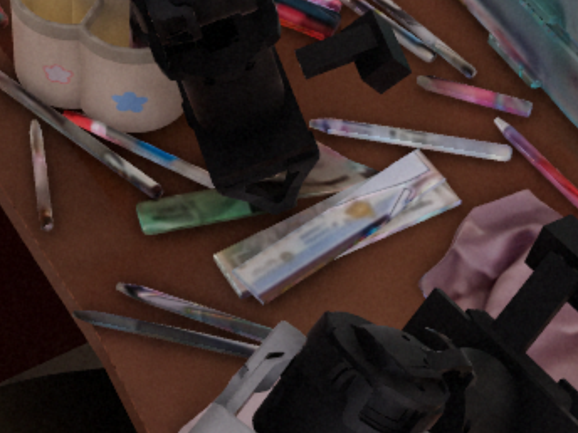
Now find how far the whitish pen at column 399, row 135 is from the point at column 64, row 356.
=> about 0.87 m
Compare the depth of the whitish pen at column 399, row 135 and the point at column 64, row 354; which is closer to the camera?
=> the whitish pen at column 399, row 135
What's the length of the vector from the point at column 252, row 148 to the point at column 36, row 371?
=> about 0.97 m
